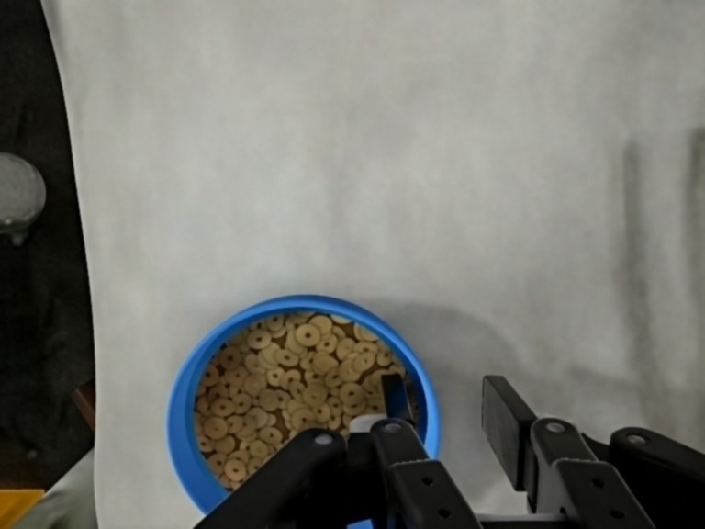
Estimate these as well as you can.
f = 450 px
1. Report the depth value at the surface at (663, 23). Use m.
0.175m.
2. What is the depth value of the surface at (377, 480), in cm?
Maybe 11.5cm.
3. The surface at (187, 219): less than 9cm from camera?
nope
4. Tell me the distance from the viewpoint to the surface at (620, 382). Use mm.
Depth: 196mm.
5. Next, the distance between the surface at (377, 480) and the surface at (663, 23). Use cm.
roughly 19.7cm
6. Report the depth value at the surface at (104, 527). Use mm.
Somewhere near 218mm.
